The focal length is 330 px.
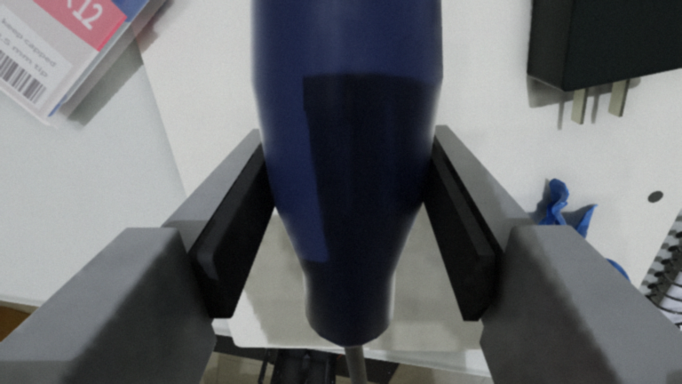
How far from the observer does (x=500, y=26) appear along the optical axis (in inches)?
4.57

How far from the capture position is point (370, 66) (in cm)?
4.4

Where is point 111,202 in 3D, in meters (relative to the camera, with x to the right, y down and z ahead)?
(-0.115, 0.005, 0.165)

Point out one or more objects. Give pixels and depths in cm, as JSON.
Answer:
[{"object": "blue handled screwdriver", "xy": [338, 99], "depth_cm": 4.5}, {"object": "blue toy", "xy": [559, 196], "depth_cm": 14.3}]

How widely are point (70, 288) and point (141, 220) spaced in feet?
0.52

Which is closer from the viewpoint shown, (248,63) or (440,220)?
(440,220)

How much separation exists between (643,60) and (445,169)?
3.32 inches

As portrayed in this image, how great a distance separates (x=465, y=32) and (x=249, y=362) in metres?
1.71

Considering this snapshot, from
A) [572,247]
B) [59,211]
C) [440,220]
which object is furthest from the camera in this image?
[59,211]

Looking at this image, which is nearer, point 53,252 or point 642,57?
point 642,57

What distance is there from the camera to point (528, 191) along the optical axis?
14.7cm

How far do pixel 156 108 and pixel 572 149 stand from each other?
17.5 centimetres

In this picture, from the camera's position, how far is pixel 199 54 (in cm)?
12.5

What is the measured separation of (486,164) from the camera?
0.465 ft

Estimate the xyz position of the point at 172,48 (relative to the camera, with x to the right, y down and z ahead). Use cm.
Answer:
(-6.3, -5.4, 12.4)

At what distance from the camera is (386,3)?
42 mm

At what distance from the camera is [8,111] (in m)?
0.14

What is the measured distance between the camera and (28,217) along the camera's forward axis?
17.2 centimetres
